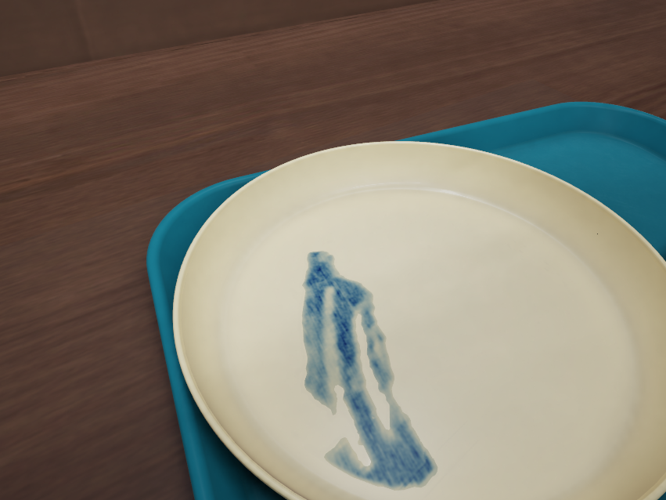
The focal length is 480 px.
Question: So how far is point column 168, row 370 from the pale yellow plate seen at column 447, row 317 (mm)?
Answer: Measured point to point, point column 168, row 370 and the pale yellow plate seen at column 447, row 317 are 102 mm apart.

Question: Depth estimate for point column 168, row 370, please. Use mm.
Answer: By my estimate, point column 168, row 370 is 157 mm from the camera.

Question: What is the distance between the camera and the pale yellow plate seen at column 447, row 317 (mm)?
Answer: In camera coordinates, the pale yellow plate seen at column 447, row 317 has a depth of 186 mm.

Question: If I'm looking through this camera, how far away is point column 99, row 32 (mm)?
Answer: The camera depth at point column 99, row 32 is 373 mm.

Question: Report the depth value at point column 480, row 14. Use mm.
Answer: Point column 480, row 14 lies at roughly 483 mm from the camera.

